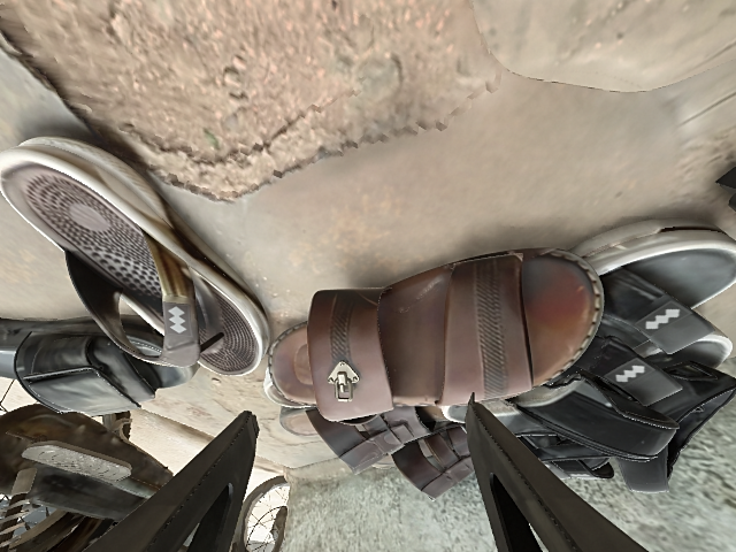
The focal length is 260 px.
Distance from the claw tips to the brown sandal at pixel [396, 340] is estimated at fifteen centimetres.
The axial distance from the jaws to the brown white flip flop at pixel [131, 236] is thirteen centimetres.
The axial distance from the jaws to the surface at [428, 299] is fourteen centimetres.
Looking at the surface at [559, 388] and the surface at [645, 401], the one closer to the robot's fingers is the surface at [559, 388].
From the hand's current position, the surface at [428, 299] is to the right.
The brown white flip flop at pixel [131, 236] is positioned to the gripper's left.
